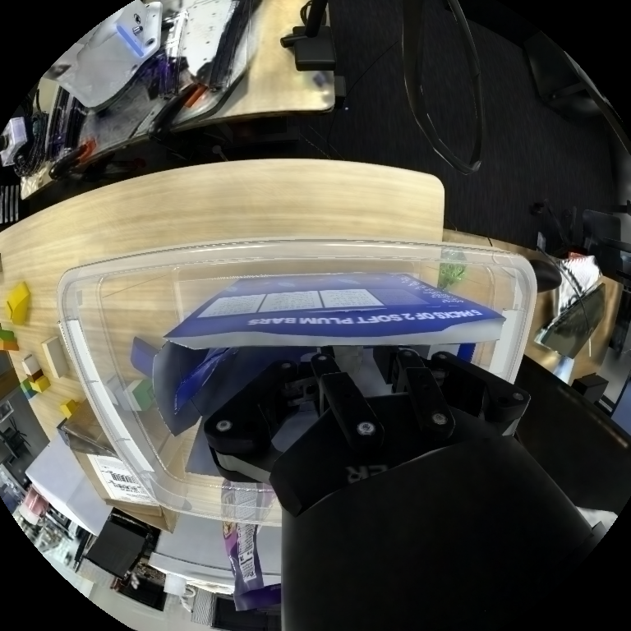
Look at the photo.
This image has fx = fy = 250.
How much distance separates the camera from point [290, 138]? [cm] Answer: 82 cm, roughly.
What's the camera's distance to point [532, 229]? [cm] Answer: Depth: 105 cm.
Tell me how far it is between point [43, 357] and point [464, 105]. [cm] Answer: Approximately 188 cm.
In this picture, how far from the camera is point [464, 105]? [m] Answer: It's 0.83 m away.
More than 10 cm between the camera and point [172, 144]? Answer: yep
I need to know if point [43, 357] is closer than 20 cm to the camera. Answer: nope
